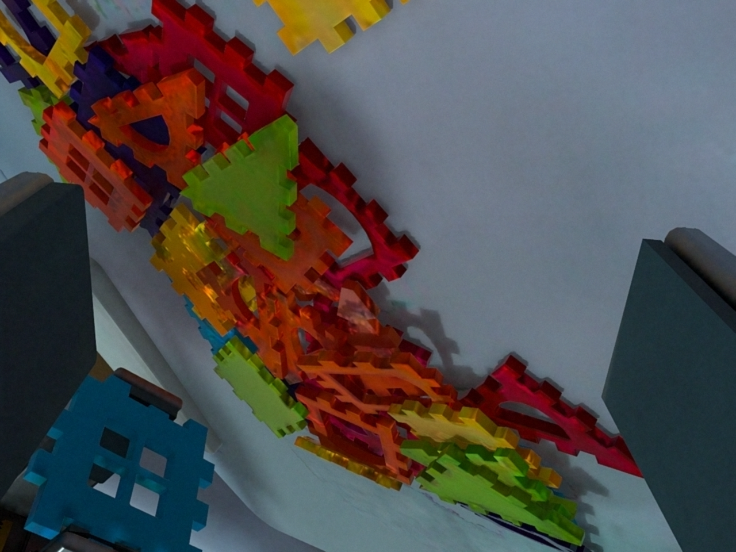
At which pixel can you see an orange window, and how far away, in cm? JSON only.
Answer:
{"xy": [91, 159], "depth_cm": 26.4}

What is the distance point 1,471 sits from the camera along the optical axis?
6.0 cm

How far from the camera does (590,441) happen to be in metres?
0.221

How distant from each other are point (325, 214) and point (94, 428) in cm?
8.8

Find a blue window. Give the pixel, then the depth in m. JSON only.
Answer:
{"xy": [106, 518], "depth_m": 0.175}

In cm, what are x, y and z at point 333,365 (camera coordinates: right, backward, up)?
(-1.2, -24.3, -3.1)

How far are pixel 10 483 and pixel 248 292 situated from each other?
21.8 cm

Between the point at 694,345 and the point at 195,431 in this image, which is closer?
the point at 694,345

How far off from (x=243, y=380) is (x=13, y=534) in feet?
0.362

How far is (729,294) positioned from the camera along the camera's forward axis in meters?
0.062

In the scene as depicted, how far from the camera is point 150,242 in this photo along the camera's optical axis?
0.986 ft

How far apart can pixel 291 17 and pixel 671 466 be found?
0.454 feet

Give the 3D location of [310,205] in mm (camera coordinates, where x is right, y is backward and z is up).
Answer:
(-17, -213, 21)

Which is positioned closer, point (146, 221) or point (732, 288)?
point (732, 288)

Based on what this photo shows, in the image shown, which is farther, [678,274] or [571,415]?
[571,415]

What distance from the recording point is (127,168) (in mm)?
258

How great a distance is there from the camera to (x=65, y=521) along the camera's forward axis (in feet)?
0.553

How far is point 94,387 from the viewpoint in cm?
19.6

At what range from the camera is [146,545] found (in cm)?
17.9
